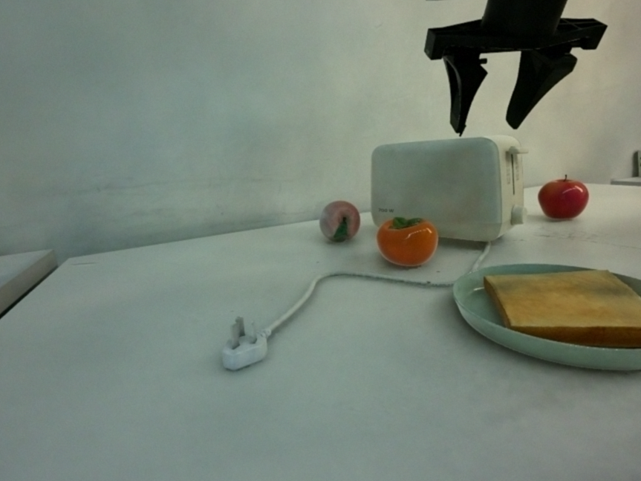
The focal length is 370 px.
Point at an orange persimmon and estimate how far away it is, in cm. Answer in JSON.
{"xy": [393, 241], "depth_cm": 49.1}
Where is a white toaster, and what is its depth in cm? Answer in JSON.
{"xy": [490, 191], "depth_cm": 52.7}
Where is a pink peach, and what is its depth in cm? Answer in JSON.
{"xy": [335, 229], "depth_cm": 64.8}
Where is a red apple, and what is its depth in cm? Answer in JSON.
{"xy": [561, 192], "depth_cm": 67.0}
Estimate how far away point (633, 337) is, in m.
0.27
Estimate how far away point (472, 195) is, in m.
0.54
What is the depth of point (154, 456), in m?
0.22
